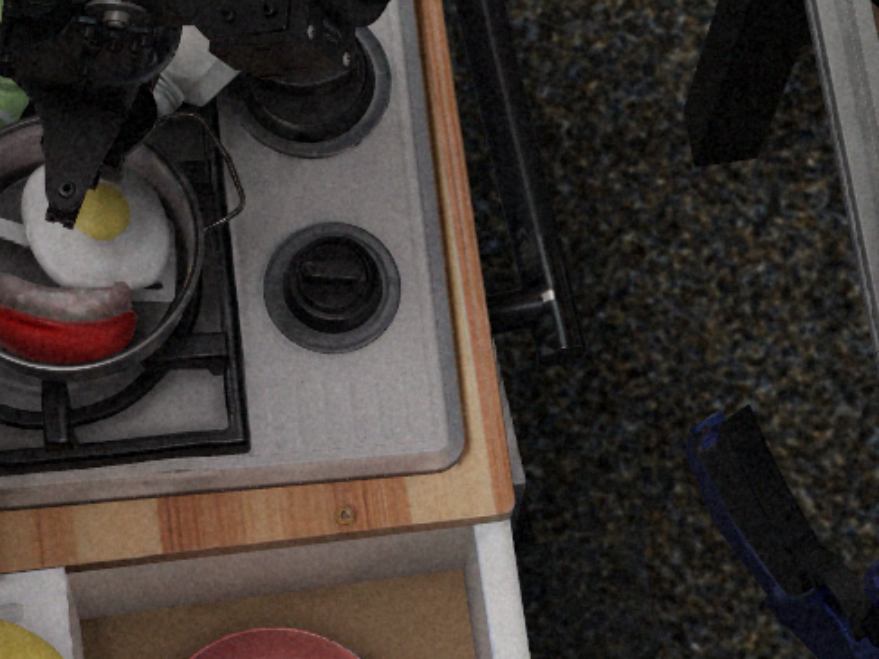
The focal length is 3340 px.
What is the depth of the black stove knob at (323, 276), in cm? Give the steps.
Physical size ≈ 3.6 cm
Edge pixels: (297, 250), (368, 320)
Size in pixels = sqrt((368 - 297)^2 + (320 - 250)^2) = 100 px
Distance = focal length * physical size / size in pixels = 3340 * 3.6 / 100 = 120.2 cm
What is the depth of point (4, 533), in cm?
119.2
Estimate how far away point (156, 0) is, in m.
0.96
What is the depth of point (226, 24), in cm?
93.1
